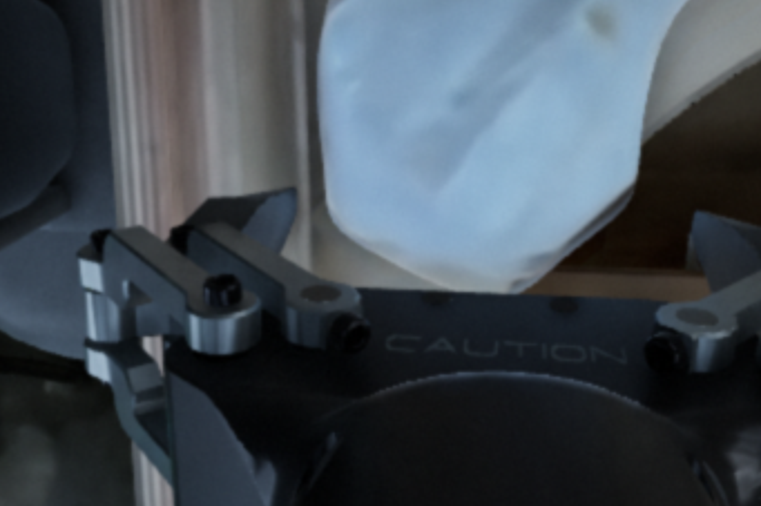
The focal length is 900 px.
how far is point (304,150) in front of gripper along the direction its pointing Approx. 7.5 centimetres.
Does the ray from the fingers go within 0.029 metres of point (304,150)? No.
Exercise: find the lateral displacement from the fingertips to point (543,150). 1.4 centimetres to the right.
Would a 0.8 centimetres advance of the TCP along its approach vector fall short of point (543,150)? Yes.
